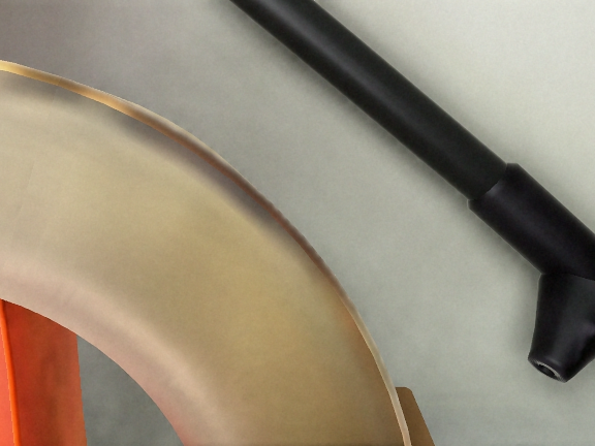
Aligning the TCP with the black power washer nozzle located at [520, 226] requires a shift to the right.
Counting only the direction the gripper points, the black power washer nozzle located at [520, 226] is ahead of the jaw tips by 5.9 cm.
